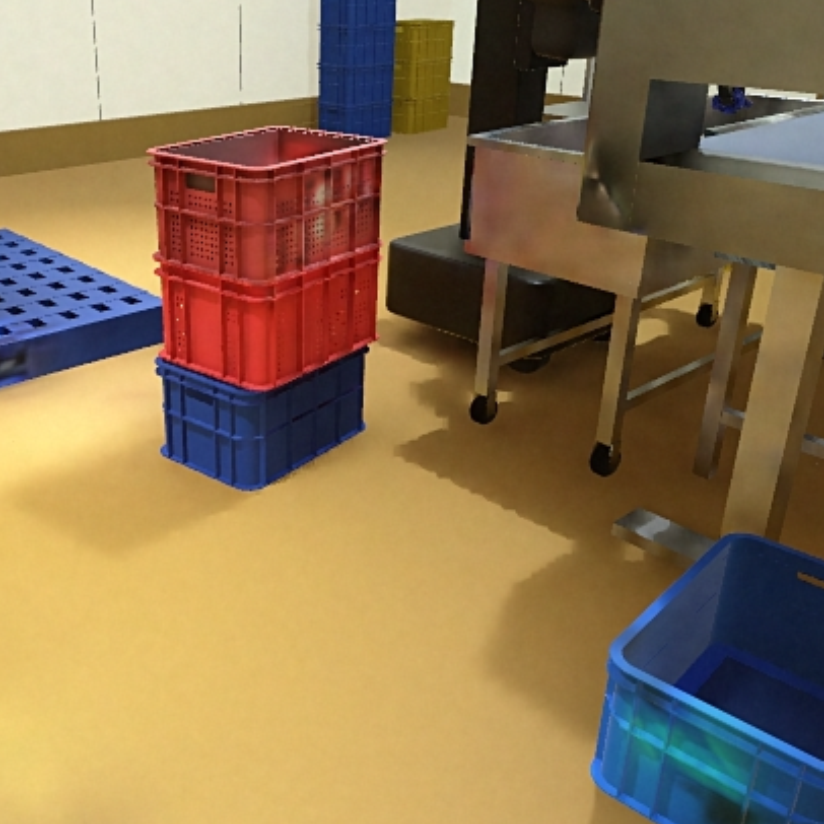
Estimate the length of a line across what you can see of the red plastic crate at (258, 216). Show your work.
Actual size ≈ 54.6 cm
Edge pixels: (154, 204), (381, 204)
Size in the image = 381 − 154 = 227 px
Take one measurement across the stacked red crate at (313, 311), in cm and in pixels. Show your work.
Actual size ≈ 54.6 cm
Edge pixels: (162, 328), (377, 312)
Size in the image = √((377 − 162)² + (328 − 312)²) = 216 px
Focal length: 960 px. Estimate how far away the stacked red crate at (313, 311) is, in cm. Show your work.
Distance = focal length × actual size / size in the image = 960 × 54.6 / 216 = 242.7 cm
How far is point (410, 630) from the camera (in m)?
1.79
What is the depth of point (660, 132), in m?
1.78
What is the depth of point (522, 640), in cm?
176.4
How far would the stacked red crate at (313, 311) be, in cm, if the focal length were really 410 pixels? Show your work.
Distance = focal length × actual size / size in the image = 410 × 54.6 / 216 = 103.6 cm
